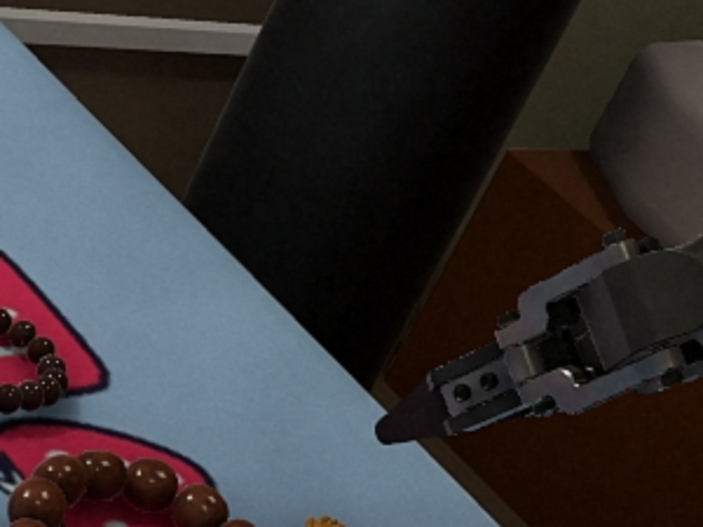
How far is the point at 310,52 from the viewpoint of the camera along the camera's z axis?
3.003ft

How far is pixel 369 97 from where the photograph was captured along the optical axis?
35.72 inches

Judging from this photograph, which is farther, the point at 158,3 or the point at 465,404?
the point at 158,3

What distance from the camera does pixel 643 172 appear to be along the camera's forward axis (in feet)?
6.86

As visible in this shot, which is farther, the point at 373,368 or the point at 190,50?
the point at 190,50

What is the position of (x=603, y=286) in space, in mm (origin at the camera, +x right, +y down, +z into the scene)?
(68, 6, 547)

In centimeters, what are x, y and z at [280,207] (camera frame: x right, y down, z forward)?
(-3.3, -2.6, 93.8)

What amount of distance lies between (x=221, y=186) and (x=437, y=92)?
0.12m

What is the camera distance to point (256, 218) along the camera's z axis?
3.101 ft

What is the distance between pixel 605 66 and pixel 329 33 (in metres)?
1.47

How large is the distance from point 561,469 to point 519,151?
0.34 metres

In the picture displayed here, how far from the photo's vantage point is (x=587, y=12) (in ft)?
7.36

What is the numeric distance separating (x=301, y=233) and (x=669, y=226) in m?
1.18

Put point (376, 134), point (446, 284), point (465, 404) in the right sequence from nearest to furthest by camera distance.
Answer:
point (465, 404)
point (376, 134)
point (446, 284)

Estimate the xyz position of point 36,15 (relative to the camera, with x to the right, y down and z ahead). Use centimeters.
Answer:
(-26.7, -21.0, 169.4)

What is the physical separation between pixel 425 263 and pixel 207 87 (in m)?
0.97

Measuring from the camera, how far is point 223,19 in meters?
1.87

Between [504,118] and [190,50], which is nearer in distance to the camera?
[504,118]

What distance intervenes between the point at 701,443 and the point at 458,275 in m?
0.35

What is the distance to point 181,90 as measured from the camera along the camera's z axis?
6.196ft

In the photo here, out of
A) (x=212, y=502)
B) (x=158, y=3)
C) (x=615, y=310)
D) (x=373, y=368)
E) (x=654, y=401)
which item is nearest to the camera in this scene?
(x=615, y=310)

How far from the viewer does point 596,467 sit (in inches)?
83.44

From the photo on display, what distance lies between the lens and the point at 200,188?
3.198 feet
